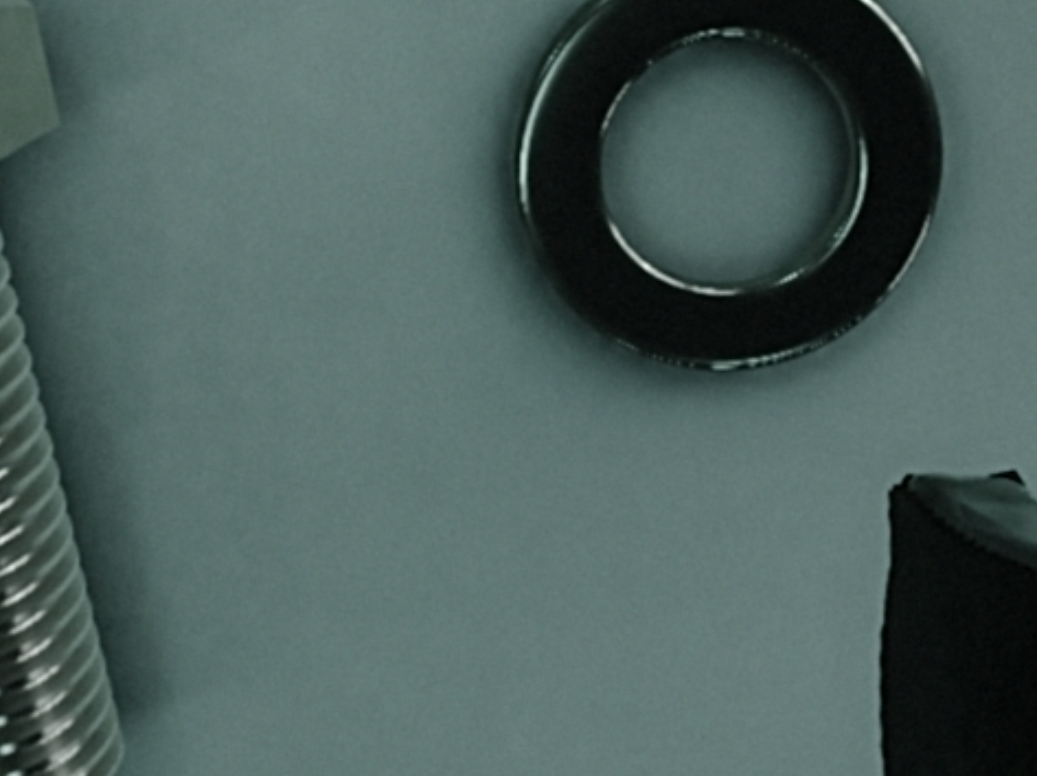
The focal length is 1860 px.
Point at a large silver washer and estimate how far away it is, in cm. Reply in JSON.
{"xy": [746, 334], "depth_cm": 15.5}
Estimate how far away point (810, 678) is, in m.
0.165
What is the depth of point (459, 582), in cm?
16.3
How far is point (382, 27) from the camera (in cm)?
15.4
